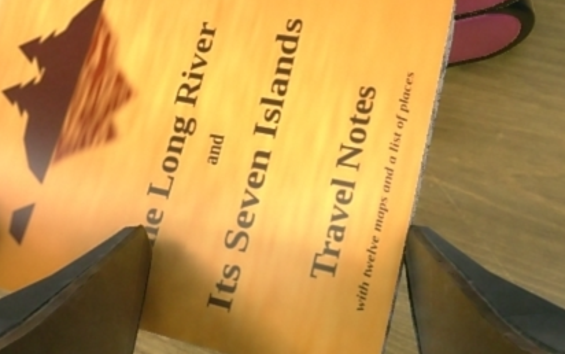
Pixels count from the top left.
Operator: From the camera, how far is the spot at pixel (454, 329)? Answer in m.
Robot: 0.106
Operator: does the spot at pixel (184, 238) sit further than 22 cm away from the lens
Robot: nope
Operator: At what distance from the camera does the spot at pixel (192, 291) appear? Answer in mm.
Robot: 153
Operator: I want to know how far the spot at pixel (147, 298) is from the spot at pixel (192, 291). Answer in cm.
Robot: 1.2
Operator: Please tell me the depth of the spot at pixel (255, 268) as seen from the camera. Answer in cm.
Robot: 15.1
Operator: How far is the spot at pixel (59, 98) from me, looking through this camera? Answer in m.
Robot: 0.177
